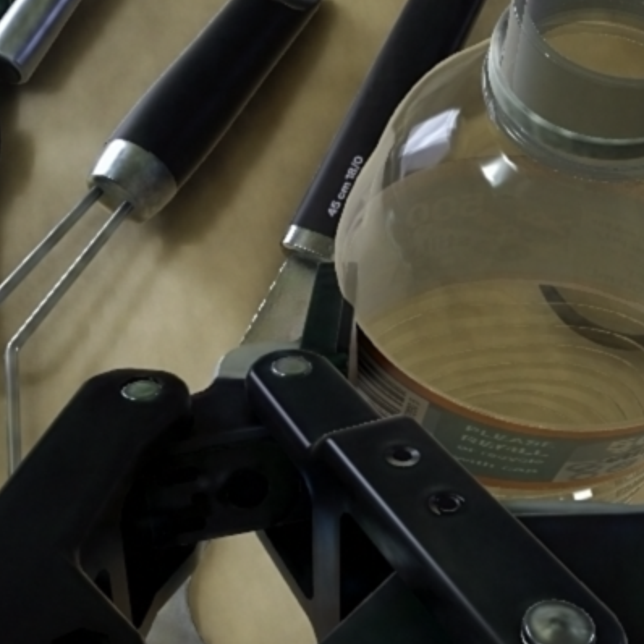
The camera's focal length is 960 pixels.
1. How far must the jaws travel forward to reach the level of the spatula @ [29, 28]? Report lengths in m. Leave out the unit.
0.212
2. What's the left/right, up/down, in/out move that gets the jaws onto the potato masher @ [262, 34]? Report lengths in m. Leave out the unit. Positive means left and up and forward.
(0.073, 0.013, 0.206)
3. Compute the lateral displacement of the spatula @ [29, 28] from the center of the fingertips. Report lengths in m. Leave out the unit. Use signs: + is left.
0.161
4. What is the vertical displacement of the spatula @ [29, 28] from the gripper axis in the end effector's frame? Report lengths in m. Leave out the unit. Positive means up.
0.014
